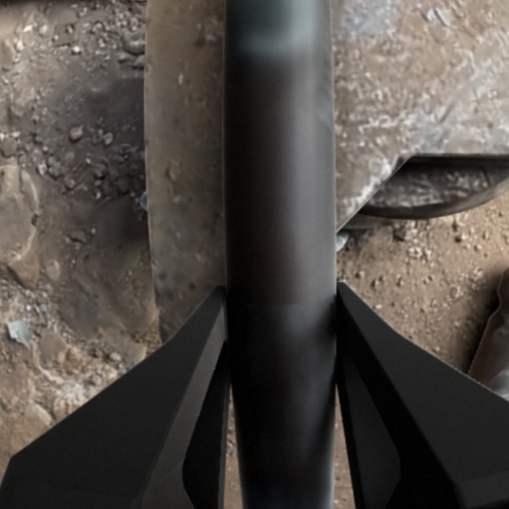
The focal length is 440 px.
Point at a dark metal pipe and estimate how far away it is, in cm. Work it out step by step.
Location: (280, 488)
Opposite edges: (223, 181), (335, 179)
Size in the image = sqrt((335 - 223)**2 + (181 - 179)**2) = 112 px
True size ~ 2.6 cm
Depth = focal length * true size / size in the image = 440 * 2.6 / 112 = 10.2 cm
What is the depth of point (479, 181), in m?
0.15
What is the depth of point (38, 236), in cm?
22.1
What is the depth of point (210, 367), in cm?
7.9
